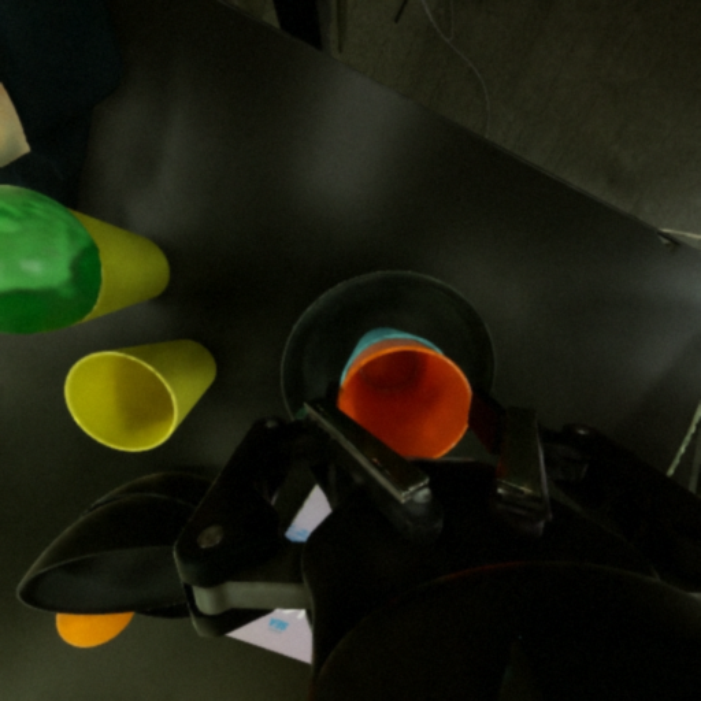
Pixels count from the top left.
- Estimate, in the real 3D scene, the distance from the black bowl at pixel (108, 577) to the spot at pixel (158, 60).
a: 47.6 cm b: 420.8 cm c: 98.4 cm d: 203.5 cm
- a
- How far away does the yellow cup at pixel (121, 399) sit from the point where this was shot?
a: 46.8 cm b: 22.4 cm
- b
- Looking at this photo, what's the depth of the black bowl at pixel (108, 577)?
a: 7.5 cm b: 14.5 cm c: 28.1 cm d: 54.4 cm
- c
